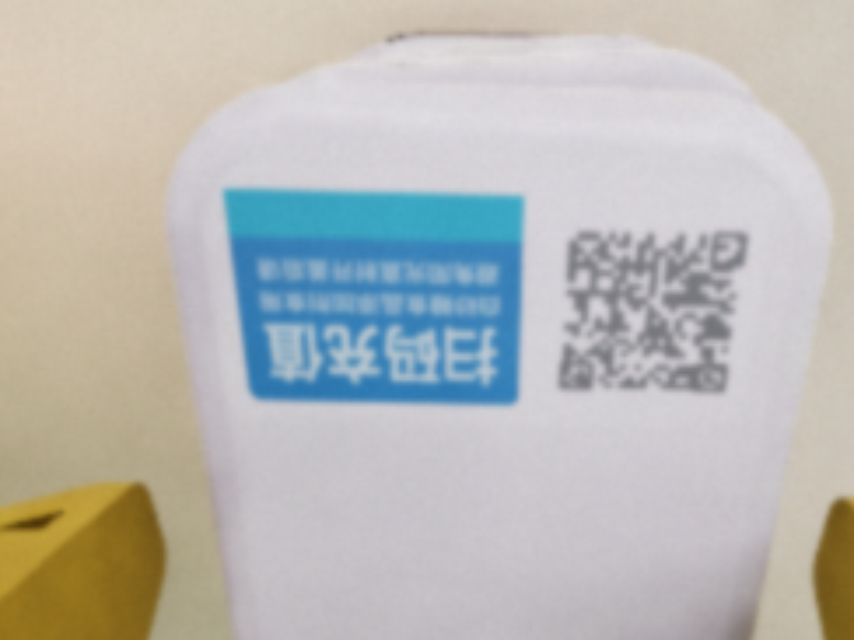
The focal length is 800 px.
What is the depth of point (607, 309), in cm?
7.1
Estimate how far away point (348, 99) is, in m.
0.066
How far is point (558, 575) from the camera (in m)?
0.084
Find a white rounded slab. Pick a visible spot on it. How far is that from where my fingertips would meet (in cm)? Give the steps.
Where the fingertips would meet: pixel (492, 516), depth ≈ 9.6 cm
White rounded slab: pixel (369, 330), depth ≈ 7.2 cm
Ahead = object depth - fingertip depth = 7.2 - 9.6 = -2.4 cm
Right of the fingertips ≈ -1.0 cm
Down from the fingertips ≈ -2.2 cm
Total distance = √(ahead² + right² + down²) = √((-2.4)² + (-1.0)² + (-2.2)²) = 3.4 cm
